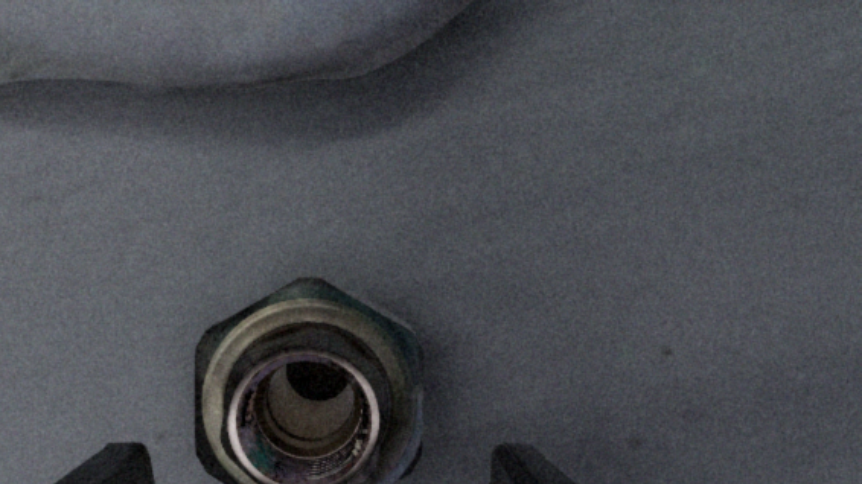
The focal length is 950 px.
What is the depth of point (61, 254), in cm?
20.1
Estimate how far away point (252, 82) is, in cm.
16.6
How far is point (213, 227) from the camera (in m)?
0.201
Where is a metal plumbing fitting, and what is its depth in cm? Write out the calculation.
Position in the image: (255, 394)
Opposite edges: (194, 399), (423, 399)
Span in pixels = 423 - 194 = 229 px
Real span ≈ 3.9 cm
Depth = focal length × real span / span in pixels = 950 × 3.9 / 229 = 16.2 cm
